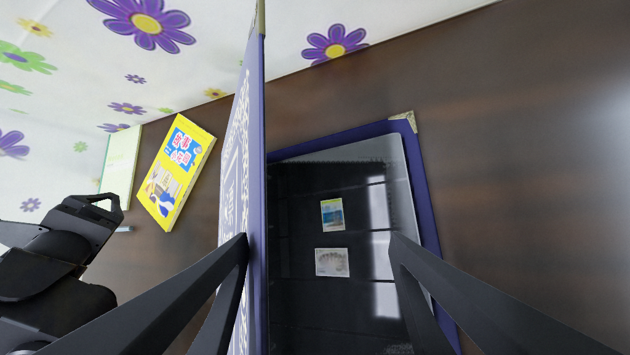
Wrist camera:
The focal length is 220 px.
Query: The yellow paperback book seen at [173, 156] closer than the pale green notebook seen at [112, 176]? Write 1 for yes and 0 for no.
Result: 1
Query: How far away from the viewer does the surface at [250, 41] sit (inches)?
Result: It's about 5.6 inches away.
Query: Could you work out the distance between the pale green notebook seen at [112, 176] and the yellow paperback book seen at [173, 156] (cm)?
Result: That's roughly 25.0 centimetres.
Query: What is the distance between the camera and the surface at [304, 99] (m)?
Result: The surface at [304, 99] sits about 0.351 metres away.
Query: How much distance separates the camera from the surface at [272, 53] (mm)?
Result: 330 millimetres.
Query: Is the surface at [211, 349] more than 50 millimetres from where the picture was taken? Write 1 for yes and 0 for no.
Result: 1
